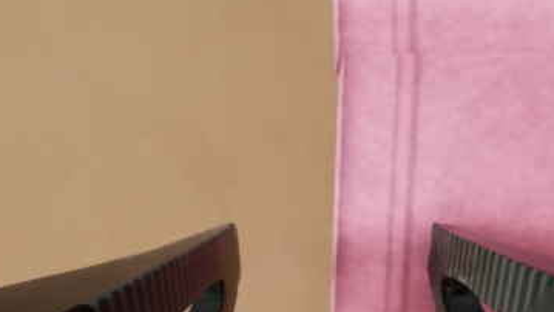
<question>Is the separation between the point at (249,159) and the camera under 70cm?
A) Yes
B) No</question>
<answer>A)</answer>
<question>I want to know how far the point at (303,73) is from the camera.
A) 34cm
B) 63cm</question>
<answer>A)</answer>
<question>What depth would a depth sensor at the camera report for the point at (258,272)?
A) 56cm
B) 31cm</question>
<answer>B)</answer>
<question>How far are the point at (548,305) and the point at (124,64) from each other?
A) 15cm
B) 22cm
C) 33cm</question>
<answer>C)</answer>
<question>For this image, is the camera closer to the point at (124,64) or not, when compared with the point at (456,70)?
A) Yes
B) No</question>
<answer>B)</answer>
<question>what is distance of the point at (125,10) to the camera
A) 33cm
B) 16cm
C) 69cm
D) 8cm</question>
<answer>A)</answer>
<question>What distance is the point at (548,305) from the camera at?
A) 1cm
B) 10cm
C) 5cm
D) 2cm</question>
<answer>C)</answer>
